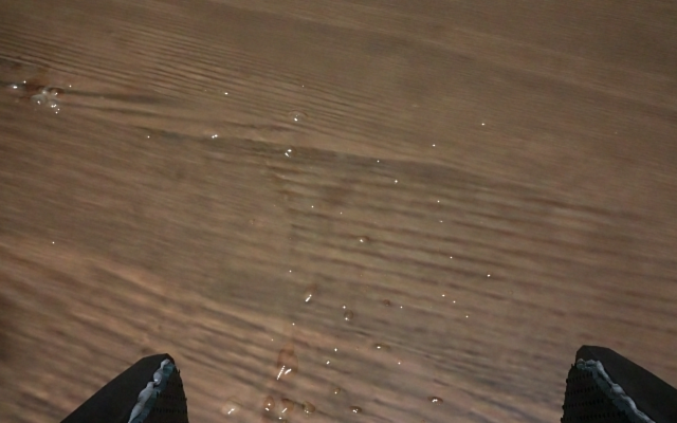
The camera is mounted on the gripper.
1. What's the distance between the gripper's fingertips and the point at (619,311)?
approximately 301 millimeters
2. Does the point at (464,373) sit on the left-hand side of the gripper in this picture?
no
3. From fingertips to the point at (611,306), what's the distance?
approximately 301 millimeters
